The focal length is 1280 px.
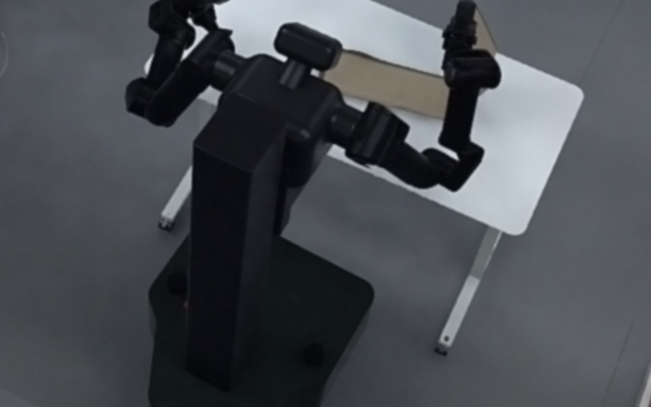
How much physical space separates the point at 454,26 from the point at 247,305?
2.973ft

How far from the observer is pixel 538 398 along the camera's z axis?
4150 mm

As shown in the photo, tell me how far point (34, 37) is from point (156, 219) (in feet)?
3.050

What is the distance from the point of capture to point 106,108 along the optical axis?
4.624 m

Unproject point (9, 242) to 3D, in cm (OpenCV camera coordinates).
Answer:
(-105.0, 12.9, 427.4)

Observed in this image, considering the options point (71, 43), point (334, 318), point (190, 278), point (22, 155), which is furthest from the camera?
point (71, 43)

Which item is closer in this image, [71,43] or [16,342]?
[16,342]

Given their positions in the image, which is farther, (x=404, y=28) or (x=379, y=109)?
(x=404, y=28)

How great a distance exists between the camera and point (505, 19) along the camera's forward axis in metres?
5.070

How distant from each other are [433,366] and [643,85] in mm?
1533

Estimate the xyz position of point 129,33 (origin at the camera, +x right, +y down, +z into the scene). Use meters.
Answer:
(-0.740, -0.641, 4.830)

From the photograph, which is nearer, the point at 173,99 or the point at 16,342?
the point at 173,99

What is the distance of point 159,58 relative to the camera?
3.425 metres

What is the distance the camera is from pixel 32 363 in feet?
13.253

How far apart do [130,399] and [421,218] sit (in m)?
1.203

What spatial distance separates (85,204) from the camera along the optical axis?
14.395 ft

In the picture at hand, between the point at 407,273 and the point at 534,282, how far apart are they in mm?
442

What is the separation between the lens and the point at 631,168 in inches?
185.63

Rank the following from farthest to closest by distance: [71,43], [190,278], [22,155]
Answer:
[71,43]
[22,155]
[190,278]

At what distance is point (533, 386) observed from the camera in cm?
417.2

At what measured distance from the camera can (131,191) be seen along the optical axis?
14.555 feet

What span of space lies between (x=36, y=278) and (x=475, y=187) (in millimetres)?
1521

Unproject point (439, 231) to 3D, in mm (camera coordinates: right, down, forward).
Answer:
(397, 99, 4472)
